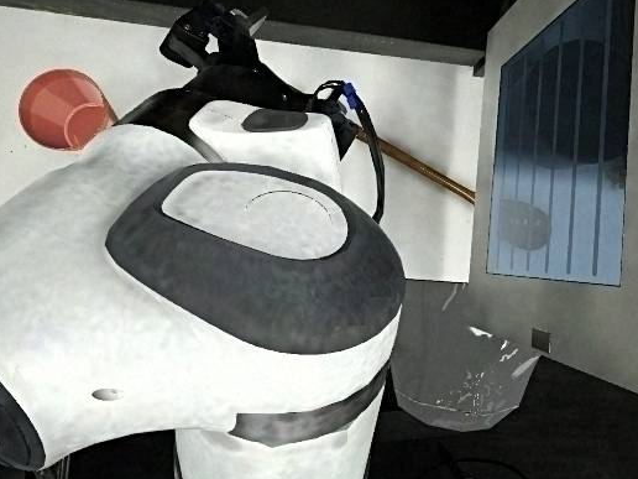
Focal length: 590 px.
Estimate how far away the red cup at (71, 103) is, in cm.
52.7
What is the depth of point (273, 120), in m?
0.297
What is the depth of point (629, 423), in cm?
153.3
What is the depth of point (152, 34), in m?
0.634
